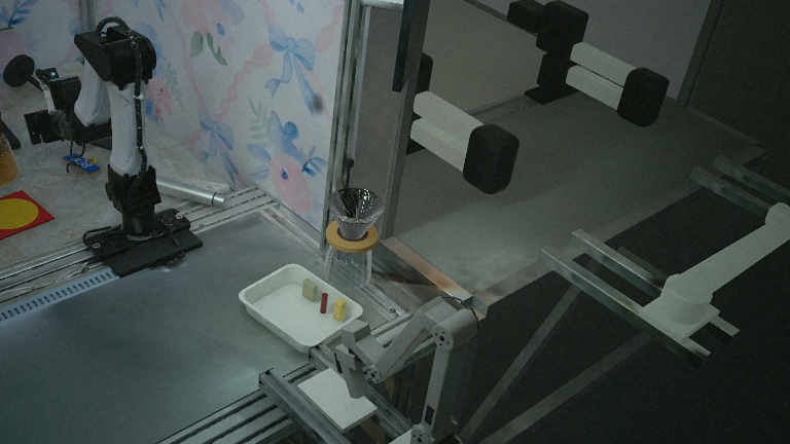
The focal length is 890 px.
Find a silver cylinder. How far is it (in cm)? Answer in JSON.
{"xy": [180, 189], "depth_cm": 189.7}
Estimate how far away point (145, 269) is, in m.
1.71
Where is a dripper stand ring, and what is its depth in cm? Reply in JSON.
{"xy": [356, 246], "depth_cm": 167.4}
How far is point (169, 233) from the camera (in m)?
1.76
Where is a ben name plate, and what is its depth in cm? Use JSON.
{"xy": [86, 164], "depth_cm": 195.8}
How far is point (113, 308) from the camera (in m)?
1.61
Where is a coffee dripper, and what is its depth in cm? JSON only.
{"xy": [354, 212], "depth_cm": 170.6}
